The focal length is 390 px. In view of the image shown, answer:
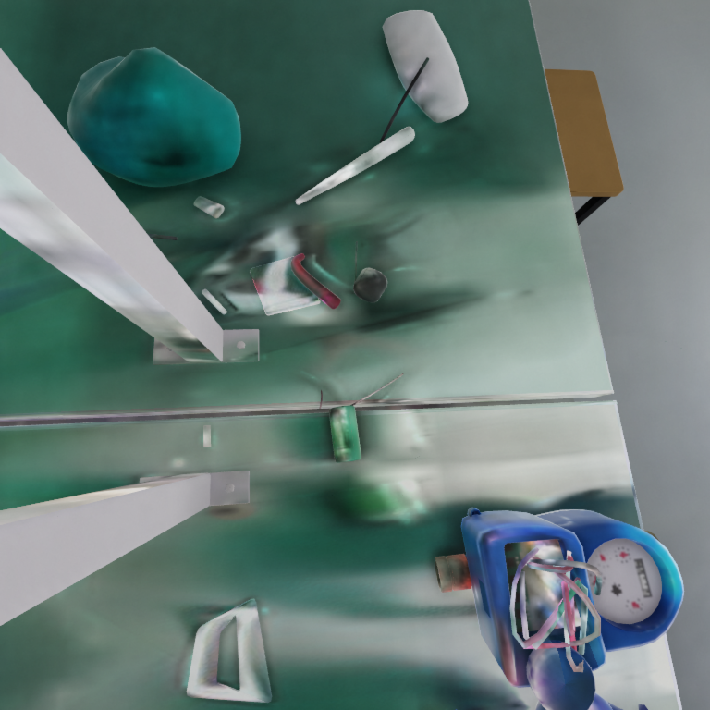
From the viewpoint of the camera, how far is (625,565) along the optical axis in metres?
0.298

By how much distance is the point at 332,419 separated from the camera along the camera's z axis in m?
0.378

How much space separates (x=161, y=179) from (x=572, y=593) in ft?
1.659

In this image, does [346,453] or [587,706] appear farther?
[346,453]

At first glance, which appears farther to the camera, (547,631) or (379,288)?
(379,288)

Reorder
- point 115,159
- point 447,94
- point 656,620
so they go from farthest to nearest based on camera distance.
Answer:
point 447,94, point 115,159, point 656,620

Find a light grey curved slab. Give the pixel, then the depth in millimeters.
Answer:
[423,30], 493 millimeters

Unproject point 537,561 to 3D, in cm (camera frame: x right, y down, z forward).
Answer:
(12.7, 14.3, 27.3)

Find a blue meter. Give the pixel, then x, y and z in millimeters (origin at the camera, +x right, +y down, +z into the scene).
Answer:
(533,570), at (128, 154, 282)

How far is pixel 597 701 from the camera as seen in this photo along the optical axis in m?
0.318

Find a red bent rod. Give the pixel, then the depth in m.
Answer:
(326, 293), 0.416 m

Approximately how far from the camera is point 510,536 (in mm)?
282

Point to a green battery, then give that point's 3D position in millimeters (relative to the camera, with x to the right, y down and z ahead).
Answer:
(346, 418), at (-8, 60, 374)

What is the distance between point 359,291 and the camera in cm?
41.2

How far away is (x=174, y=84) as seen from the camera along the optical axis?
1.188ft

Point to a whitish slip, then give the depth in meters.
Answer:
(290, 294), 0.424 meters

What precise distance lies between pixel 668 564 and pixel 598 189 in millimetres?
846

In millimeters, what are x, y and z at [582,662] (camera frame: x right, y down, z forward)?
(146, 197, 253)

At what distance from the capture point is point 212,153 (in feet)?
1.294

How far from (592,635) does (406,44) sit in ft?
2.014

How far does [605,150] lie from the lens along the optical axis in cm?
90.5

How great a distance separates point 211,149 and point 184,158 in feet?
0.090
